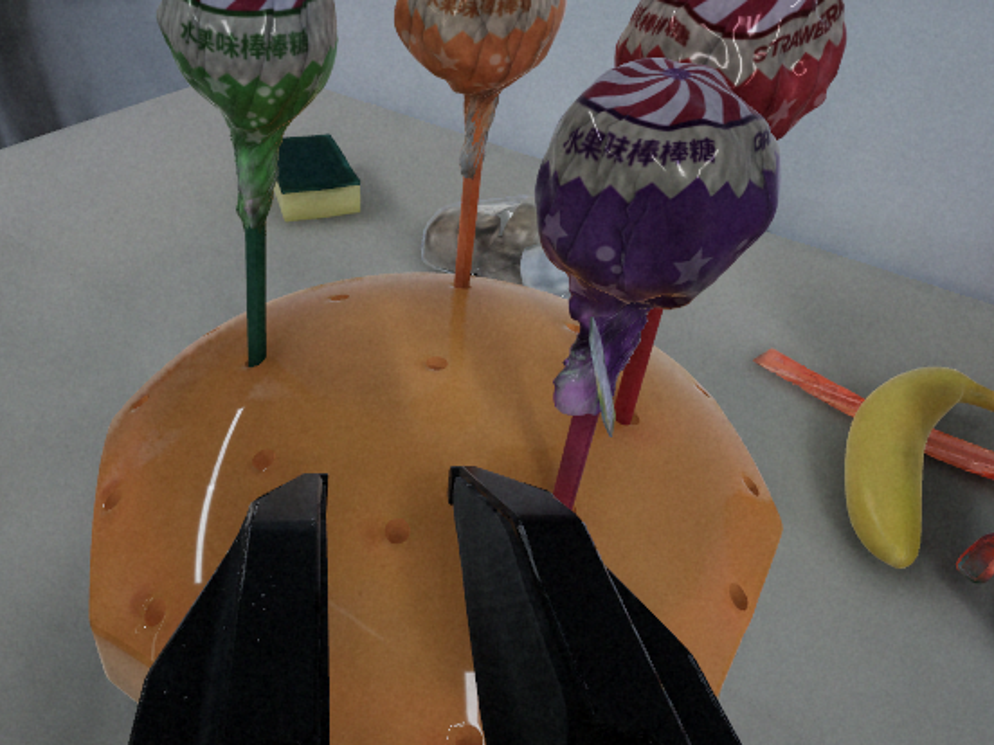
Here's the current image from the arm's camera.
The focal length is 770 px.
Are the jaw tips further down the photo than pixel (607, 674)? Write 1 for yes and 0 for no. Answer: 0
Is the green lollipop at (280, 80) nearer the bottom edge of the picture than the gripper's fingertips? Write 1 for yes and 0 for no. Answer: 0
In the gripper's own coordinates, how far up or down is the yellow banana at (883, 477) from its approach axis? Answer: down by 15.9 cm
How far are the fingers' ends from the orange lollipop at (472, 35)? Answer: 7.4 cm
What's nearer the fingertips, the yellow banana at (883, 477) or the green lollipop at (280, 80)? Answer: the green lollipop
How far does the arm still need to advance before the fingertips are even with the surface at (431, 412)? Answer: 3.6 cm
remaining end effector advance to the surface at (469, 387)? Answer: 4.2 cm
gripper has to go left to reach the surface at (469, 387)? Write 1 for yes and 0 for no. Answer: 0
